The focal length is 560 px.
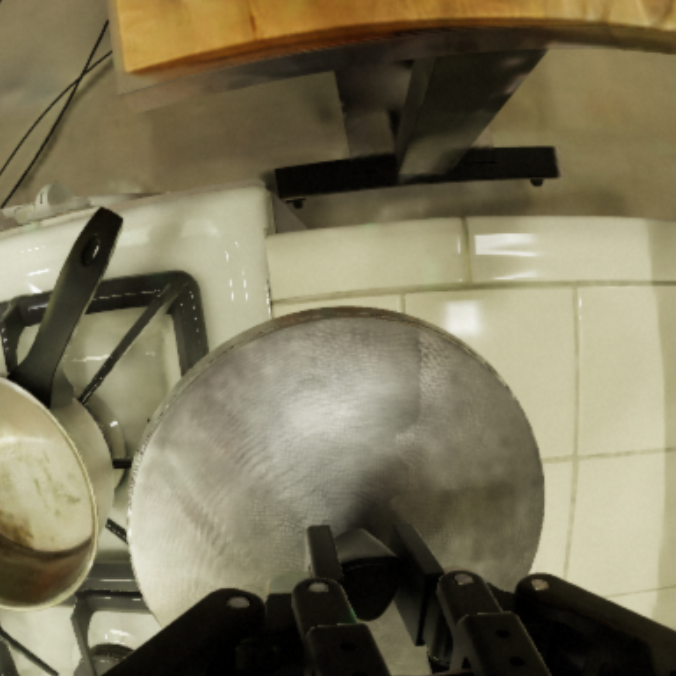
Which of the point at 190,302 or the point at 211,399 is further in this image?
the point at 190,302

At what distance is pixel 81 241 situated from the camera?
26.1cm

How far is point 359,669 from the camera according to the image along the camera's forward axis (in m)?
0.079

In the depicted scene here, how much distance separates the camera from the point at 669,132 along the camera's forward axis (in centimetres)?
118.7

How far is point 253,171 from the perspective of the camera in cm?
122.8

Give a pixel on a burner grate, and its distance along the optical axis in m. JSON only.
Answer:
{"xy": [167, 297], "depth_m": 0.321}

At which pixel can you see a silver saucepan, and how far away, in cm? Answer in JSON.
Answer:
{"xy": [4, 531], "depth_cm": 33.5}

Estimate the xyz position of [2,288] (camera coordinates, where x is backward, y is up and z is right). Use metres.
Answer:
(-0.345, 0.043, -0.235)

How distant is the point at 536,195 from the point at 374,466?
1.194 m

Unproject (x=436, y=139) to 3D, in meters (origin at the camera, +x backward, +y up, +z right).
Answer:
(-0.846, 0.317, 0.162)

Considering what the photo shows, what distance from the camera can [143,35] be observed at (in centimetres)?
36.5

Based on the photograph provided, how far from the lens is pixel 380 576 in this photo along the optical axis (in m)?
0.146

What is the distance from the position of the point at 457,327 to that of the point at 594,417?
0.362ft

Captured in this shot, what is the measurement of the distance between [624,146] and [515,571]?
131.6cm

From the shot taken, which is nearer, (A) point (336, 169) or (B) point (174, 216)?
(B) point (174, 216)

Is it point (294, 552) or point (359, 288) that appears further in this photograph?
point (359, 288)

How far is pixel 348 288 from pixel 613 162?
116.3 cm

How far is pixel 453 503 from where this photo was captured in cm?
18.1

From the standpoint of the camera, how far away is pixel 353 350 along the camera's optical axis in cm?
17.5
